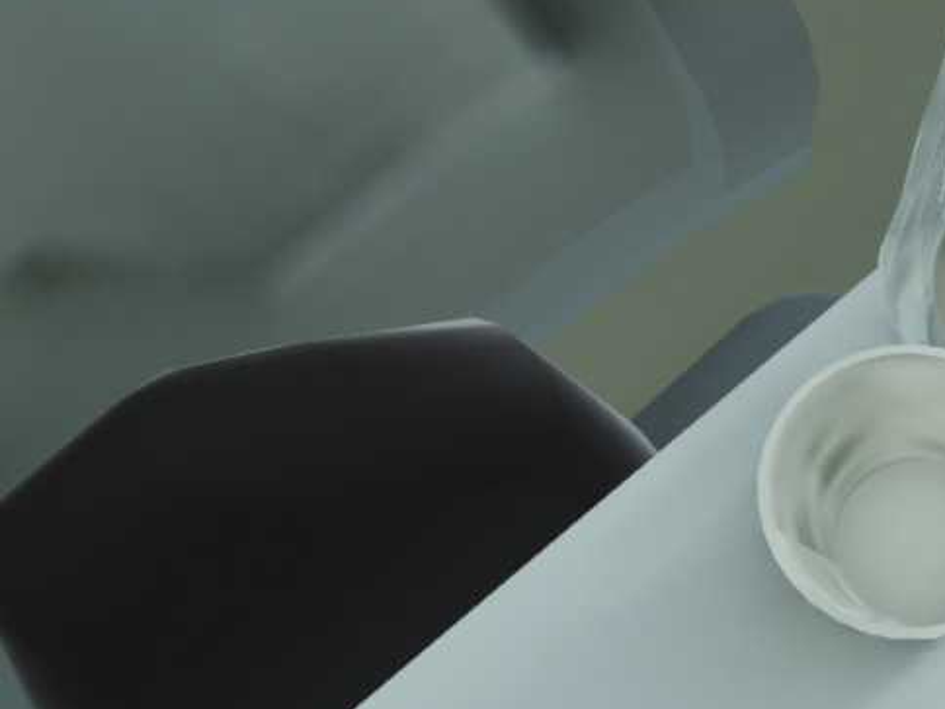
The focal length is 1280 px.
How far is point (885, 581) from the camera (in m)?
0.36
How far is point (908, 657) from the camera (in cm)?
35.4
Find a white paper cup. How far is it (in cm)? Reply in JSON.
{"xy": [848, 500], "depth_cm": 36.7}
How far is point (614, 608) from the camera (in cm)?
37.9
